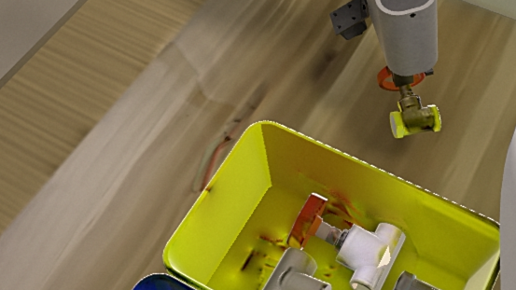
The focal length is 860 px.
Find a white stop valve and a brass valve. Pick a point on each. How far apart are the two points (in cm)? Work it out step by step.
White stop valve: pixel (387, 241), depth ~ 78.3 cm
Brass valve: pixel (418, 117), depth ~ 85.0 cm
Gap in the image plane ~ 11.8 cm
Depth gap = 85.0 - 78.3 = 6.7 cm
Distance = sqrt(gap in the image plane**2 + depth gap**2) = sqrt(11.8**2 + 6.7**2) = 13.6 cm
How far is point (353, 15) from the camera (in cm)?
79.6
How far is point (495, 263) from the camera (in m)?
0.719
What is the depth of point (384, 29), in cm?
71.1
